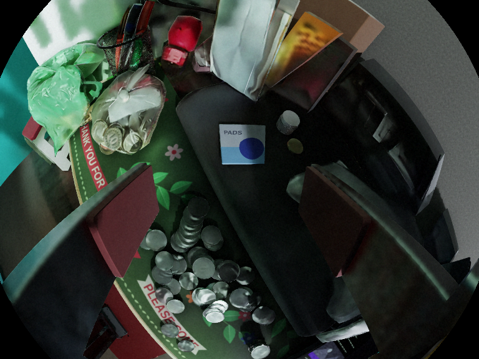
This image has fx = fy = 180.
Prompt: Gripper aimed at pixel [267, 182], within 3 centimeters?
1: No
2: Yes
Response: 1

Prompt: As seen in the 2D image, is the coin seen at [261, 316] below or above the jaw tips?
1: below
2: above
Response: 1

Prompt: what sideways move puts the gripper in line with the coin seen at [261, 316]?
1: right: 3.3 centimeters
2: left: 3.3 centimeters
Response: 1

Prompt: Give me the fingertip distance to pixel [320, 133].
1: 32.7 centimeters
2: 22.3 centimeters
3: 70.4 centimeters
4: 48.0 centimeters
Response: 2

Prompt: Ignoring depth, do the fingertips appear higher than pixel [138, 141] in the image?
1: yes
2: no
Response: 2

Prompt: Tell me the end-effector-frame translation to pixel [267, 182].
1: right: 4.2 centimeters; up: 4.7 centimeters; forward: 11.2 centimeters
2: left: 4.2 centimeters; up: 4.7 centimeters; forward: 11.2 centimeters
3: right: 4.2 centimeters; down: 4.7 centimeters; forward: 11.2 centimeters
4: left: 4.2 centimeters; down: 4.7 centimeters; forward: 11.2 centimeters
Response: 3

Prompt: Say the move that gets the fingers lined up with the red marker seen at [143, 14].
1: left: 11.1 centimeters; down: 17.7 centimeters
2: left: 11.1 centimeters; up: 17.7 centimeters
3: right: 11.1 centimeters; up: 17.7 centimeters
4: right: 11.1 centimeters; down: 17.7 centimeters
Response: 2

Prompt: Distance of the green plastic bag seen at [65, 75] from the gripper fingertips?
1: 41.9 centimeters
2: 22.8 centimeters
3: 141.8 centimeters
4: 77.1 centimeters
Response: 2

